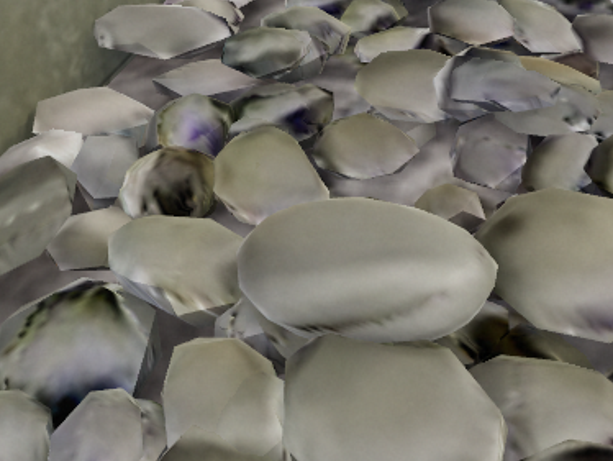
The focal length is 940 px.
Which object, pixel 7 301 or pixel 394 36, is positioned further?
pixel 394 36

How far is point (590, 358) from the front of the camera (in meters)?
0.20

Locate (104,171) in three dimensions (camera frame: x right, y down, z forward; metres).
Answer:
(-0.051, -0.015, 0.234)

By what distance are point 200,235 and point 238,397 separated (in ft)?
0.15

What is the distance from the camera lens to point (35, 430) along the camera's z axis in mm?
171

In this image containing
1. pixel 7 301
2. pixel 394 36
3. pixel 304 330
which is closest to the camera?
pixel 304 330

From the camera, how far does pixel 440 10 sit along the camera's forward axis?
291 millimetres

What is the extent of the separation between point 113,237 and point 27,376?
3.6 centimetres

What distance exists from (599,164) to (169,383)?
0.12 metres

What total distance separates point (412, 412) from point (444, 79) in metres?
0.12

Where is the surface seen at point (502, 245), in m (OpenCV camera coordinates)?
(0.041, 0.003, 0.204)

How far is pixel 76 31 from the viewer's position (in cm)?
27.7

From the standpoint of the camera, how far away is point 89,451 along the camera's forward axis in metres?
0.16

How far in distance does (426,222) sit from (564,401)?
4.0cm

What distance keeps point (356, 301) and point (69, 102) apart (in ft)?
0.42

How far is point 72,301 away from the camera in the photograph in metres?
0.20

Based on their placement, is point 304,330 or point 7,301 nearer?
point 304,330

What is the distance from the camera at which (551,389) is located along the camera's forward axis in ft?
0.58

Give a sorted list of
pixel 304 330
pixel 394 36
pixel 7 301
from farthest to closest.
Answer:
pixel 394 36, pixel 7 301, pixel 304 330

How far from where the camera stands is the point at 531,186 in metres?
0.23

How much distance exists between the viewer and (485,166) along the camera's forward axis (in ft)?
0.80

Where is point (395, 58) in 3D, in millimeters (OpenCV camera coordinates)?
(25, -49, 266)
